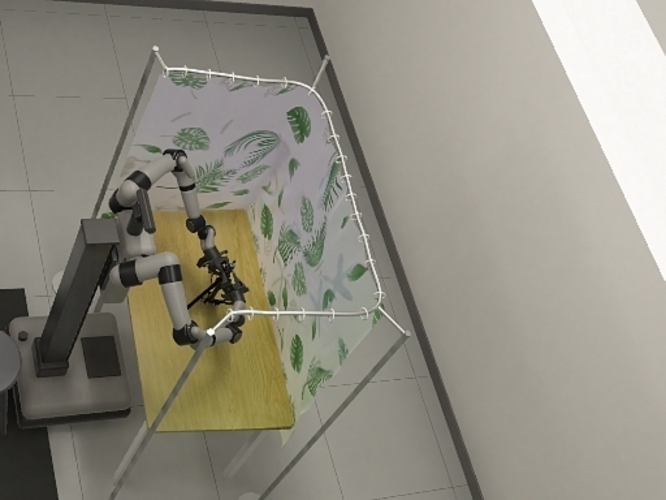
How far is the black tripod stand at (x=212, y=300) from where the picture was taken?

about 4.59 meters

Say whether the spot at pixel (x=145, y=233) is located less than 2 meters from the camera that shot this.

no

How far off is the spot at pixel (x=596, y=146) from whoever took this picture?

about 4.58 meters

